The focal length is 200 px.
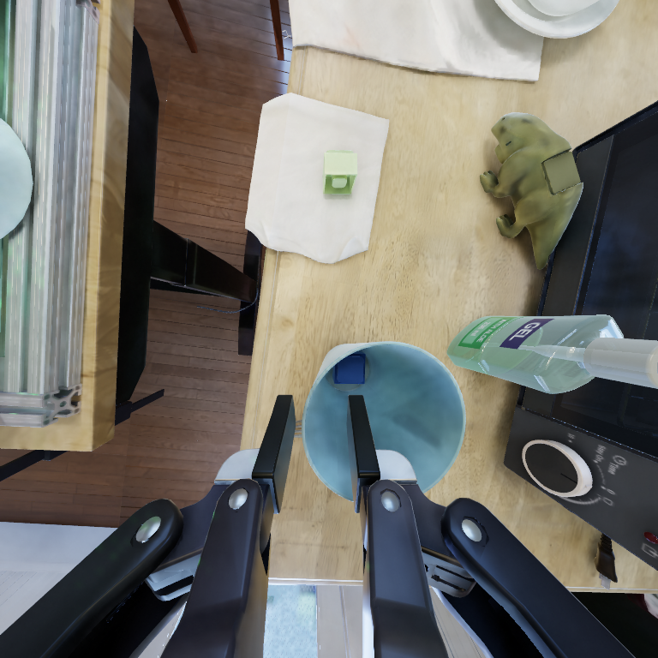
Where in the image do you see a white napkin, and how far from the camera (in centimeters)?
[278,172], 21.1 centimeters

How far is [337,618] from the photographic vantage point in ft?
2.961

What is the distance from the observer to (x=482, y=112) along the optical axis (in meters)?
0.233

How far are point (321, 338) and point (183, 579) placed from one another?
18.8cm

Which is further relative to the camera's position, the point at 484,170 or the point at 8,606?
the point at 8,606

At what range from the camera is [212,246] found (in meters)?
1.068

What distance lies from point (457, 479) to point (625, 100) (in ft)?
1.667

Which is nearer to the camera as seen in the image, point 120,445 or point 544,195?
point 544,195

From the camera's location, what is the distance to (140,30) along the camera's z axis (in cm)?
99.0

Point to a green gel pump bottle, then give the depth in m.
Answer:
(571,349), 0.139 m

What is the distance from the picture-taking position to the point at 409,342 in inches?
9.41

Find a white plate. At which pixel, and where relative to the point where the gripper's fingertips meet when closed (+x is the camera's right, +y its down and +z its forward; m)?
[529, 19], offset (0.214, -0.365, 0.111)

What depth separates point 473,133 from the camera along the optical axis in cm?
23.3

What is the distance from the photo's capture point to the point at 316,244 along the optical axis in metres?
0.222

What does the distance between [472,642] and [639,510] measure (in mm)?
1500

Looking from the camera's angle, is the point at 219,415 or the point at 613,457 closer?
the point at 613,457

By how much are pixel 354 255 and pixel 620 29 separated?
42.3 centimetres

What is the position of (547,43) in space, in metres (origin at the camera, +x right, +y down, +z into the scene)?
(0.255, -0.333, 0.236)

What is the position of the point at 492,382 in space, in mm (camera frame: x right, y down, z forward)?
(202, 66, 250)

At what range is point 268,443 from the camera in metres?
0.072

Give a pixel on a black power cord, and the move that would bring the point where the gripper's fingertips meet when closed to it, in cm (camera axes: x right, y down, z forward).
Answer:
(603,553), offset (35.4, 24.5, 15.7)
